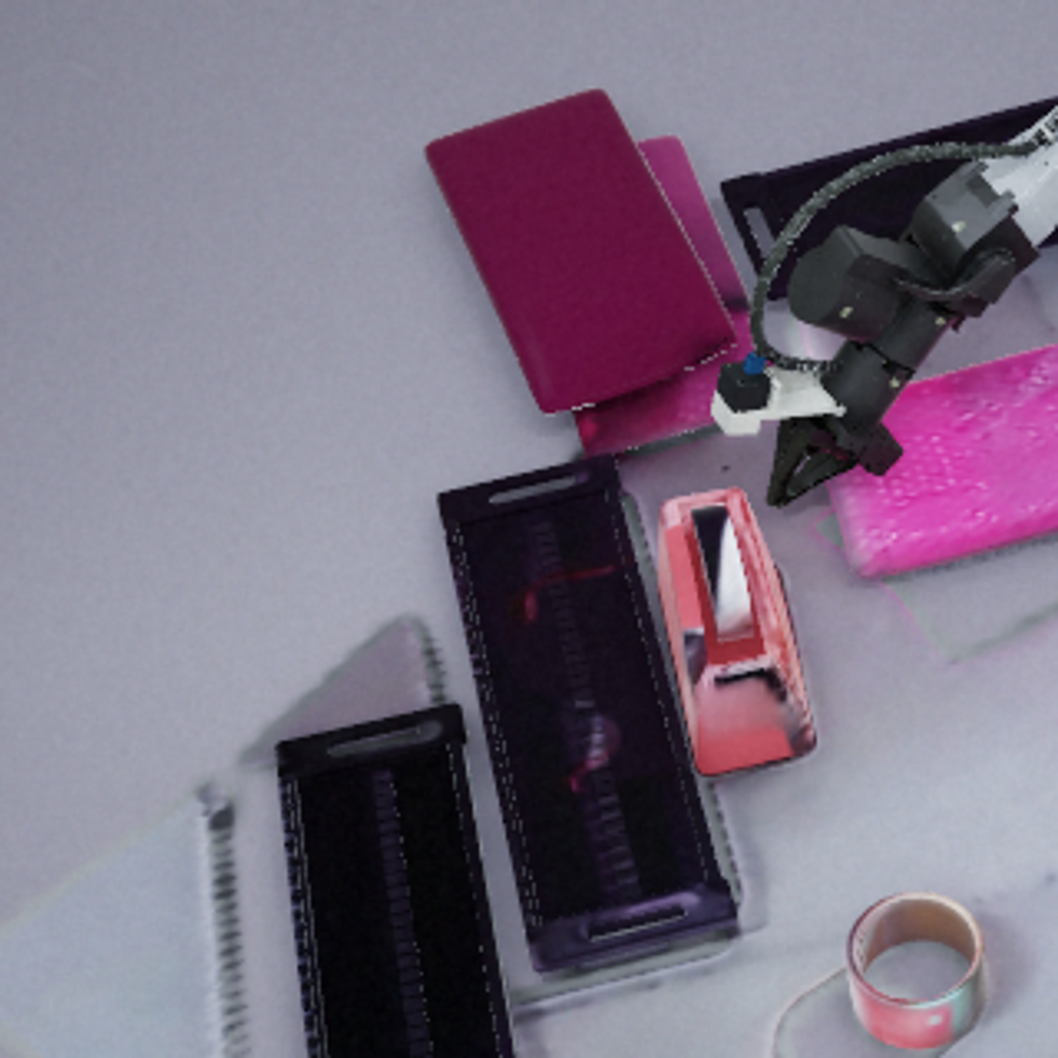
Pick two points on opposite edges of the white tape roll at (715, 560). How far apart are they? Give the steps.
Actual span ≈ 9.6 cm
Opposite edges: (708, 506), (737, 637)
Span in pixels = √((737 - 708)² + (637 - 506)²) = 134 px
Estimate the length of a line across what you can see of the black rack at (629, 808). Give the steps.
Actual span ≈ 13.6 cm
Opposite edges: (486, 734), (670, 688)
Span in pixels = √((670 - 486)² + (734 - 688)²) = 190 px
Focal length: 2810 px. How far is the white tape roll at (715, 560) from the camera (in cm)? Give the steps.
Depth = focal length × actual span / span in pixels = 2810 × 9.6 / 134 = 201.3 cm
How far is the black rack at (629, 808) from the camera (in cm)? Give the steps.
Depth = focal length × actual span / span in pixels = 2810 × 13.6 / 190 = 201.1 cm
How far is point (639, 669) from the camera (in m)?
2.045
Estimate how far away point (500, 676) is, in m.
2.053
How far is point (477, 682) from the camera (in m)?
2.031
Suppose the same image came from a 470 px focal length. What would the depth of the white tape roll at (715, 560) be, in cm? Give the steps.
Depth = focal length × actual span / span in pixels = 470 × 9.6 / 134 = 33.7 cm
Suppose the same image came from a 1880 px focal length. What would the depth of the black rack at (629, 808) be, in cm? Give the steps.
Depth = focal length × actual span / span in pixels = 1880 × 13.6 / 190 = 134.6 cm
